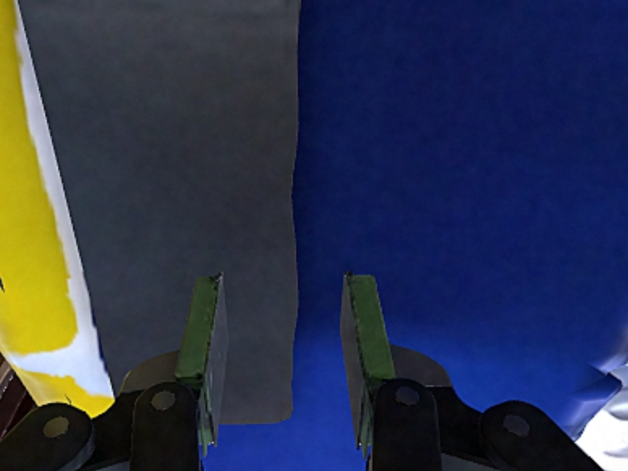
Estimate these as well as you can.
Question: If you measured straight from the spot at pixel 217,335 to the grey cloth at pixel 190,23 with a ruler, what would you get?
Answer: about 0.082 m

Question: How far back from the lens is the grey cloth at pixel 190,23?
Answer: about 0.132 m

Question: Depth estimate for the spot at pixel 217,335, please.
Answer: about 0.126 m

Question: Checking: how far is the spot at pixel 78,151 from my camera right now?
Answer: about 0.151 m

